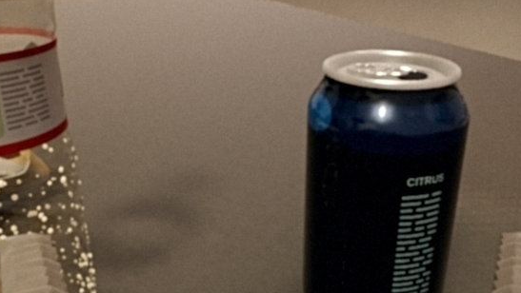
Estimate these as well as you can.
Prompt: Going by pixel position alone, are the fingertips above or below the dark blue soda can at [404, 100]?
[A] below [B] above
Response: [A] below

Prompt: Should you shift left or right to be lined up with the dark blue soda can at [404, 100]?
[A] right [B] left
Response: [A] right

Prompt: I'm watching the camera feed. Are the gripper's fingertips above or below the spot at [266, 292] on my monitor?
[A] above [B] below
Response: [A] above

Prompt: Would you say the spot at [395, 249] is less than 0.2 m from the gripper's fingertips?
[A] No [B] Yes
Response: [B] Yes

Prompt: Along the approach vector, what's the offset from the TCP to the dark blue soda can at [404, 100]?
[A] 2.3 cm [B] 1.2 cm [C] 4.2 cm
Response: [C] 4.2 cm

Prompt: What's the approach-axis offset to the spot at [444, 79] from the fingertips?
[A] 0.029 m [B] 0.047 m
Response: [B] 0.047 m

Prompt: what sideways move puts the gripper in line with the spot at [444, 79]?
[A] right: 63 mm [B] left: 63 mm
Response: [A] right: 63 mm

